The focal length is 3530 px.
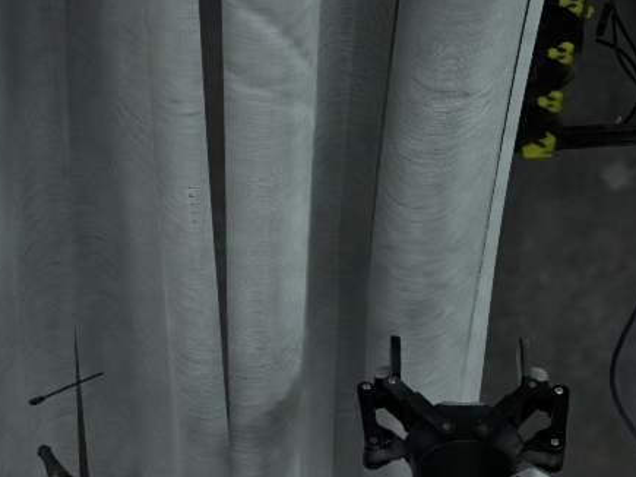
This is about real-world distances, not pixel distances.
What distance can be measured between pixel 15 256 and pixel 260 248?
0.30 metres

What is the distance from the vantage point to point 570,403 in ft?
13.02

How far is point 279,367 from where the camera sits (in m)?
2.47

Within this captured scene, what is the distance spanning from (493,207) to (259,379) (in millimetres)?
225

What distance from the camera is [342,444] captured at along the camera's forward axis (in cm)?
304.2

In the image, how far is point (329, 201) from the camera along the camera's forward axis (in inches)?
102.83

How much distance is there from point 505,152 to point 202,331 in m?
0.27

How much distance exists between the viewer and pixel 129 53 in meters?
2.24

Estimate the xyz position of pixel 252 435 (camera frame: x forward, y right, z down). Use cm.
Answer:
(255.9, -4.8, 14.3)

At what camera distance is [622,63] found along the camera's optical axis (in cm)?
391.8

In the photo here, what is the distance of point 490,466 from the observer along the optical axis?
2.40m

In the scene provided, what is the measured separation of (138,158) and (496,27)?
0.882 feet

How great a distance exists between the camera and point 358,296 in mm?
2750

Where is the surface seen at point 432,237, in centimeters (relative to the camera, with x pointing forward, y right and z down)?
(251.3, 8.1, -0.1)

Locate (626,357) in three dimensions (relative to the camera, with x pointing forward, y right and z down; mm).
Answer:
(3991, 350, 135)

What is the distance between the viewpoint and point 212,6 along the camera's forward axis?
415.1cm
